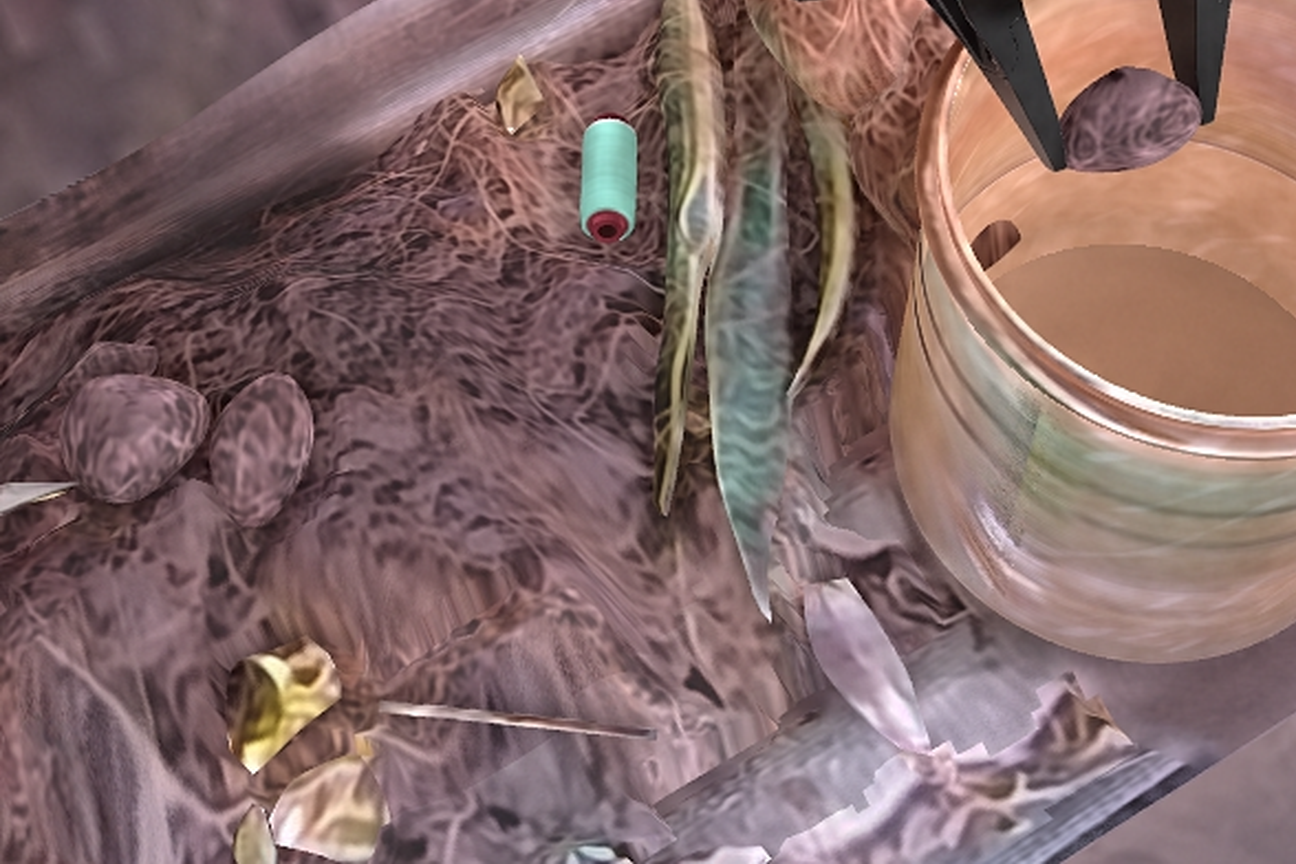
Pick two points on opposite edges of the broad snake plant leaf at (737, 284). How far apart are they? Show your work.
Physical size ≈ 3.0 cm
Opposite edges: (708, 284), (791, 284)
Size in the image = 791 - 708 = 83 px
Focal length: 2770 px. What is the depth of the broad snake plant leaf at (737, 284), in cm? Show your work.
Depth = focal length · physical size / size in the image = 2770 · 3.0 / 83 = 100.1 cm
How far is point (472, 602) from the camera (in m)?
0.900
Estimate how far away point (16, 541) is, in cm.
89.7
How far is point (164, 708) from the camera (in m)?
0.875
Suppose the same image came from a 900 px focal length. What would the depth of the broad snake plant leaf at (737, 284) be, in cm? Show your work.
Depth = focal length · physical size / size in the image = 900 · 3.0 / 83 = 32.5 cm
